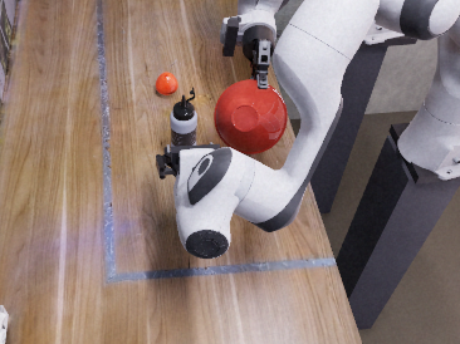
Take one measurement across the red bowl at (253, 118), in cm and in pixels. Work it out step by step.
True size ≈ 16.2 cm
Opposite edges: (218, 100), (283, 133)
Size in pixels = √((283 - 218)² + (133 - 100)²) = 73 px
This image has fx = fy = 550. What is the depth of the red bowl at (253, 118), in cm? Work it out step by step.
Distance from the camera = focal length × true size / size in pixels = 550 × 16.2 / 73 = 122.1 cm
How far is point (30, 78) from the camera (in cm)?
151.6
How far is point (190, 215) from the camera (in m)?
0.887
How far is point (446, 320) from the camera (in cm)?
195.2
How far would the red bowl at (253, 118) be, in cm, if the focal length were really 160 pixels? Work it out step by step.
Distance from the camera = focal length × true size / size in pixels = 160 × 16.2 / 73 = 35.5 cm
